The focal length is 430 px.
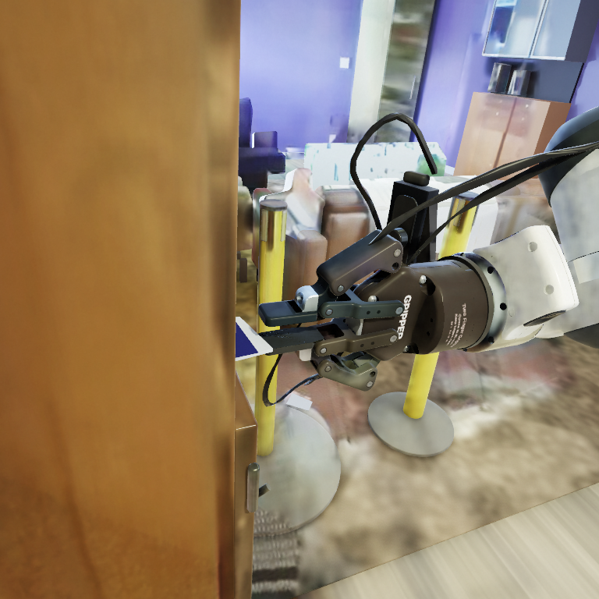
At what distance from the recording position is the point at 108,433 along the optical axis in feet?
0.744

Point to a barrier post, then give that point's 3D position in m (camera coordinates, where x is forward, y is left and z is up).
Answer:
[411, 423], at (1.712, -0.440, -0.490)

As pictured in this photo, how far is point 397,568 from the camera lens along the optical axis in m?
1.281

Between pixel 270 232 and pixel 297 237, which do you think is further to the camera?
pixel 297 237

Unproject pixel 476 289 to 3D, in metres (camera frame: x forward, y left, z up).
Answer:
(0.336, -0.137, 0.008)

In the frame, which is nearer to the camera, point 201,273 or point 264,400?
point 201,273

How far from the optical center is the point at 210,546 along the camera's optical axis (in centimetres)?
30.3

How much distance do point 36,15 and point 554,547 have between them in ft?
5.766

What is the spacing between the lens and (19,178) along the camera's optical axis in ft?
0.520

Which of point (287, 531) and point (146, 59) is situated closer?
point (146, 59)

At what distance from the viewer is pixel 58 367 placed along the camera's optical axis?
0.200 m

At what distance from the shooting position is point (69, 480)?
0.233 meters

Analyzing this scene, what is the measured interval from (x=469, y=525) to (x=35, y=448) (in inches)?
60.21

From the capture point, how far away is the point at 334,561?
1278 millimetres

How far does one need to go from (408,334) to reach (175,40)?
0.265m

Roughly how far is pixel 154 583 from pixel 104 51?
322mm

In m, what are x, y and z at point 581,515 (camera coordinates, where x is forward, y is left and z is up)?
(1.482, -0.961, -0.738)

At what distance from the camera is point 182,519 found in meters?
0.280
